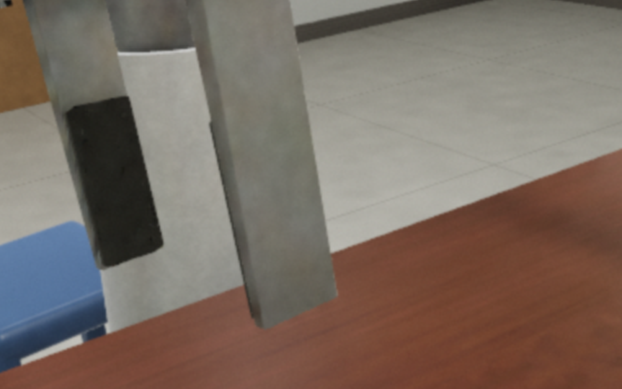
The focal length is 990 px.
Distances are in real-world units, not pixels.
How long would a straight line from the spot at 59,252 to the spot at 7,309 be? 6.6 inches.
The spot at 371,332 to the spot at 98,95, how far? 12.2 inches.
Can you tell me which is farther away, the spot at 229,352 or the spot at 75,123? The spot at 229,352.
